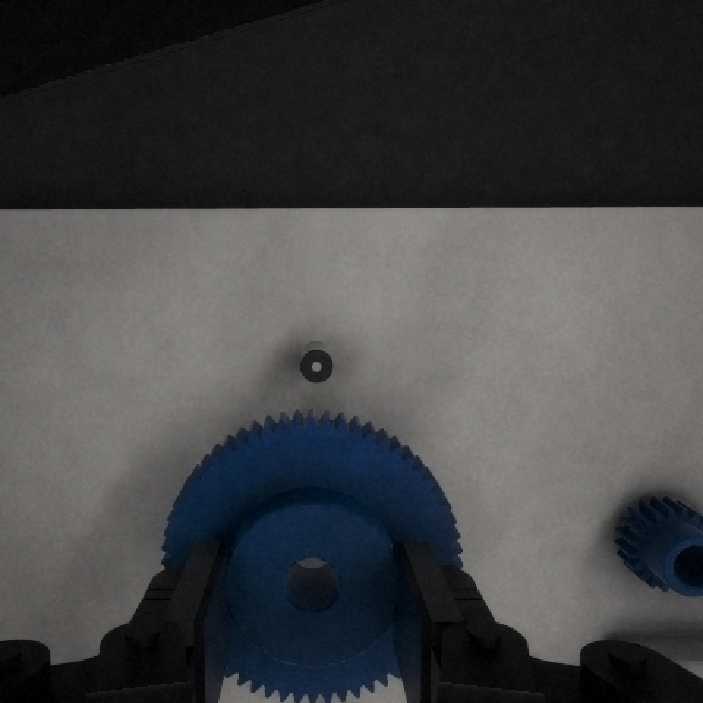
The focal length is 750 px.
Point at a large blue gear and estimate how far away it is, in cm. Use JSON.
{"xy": [276, 479], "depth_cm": 15.4}
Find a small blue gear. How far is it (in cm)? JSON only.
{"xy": [655, 552], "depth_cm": 18.1}
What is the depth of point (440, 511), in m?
0.154
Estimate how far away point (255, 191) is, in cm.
19.5
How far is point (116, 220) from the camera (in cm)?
19.0
